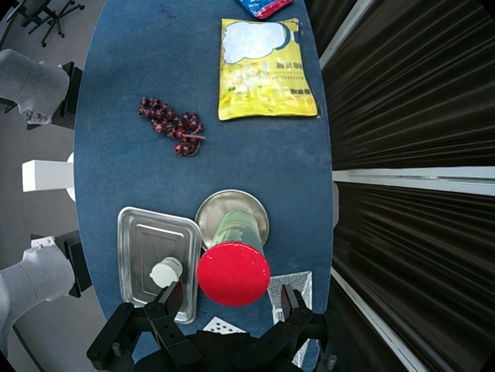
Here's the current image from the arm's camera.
how far is the white mesh rack @ 308,283 in front of gripper along the direction its pointing
I need it in cm. Round it. Tell me briefly. -> Roughly 19 centimeters.
Is the white mesh rack @ 308,283 on the gripper's right or left side? Tell me briefly. -> The white mesh rack @ 308,283? right.
The green can @ 241,281 closer than 0.86 centimeters to the fingertips? Reply YES or NO. -> NO.
In 3D, how far are the fingertips from the yellow snack bag @ 283,87? I need it in cm. Round it. Tell me briefly. -> I estimate 33 centimeters.
how far is the spot at 213,228 away from the gripper tips
I need it in cm. Round it. Tell me briefly. -> 22 centimeters, roughly.
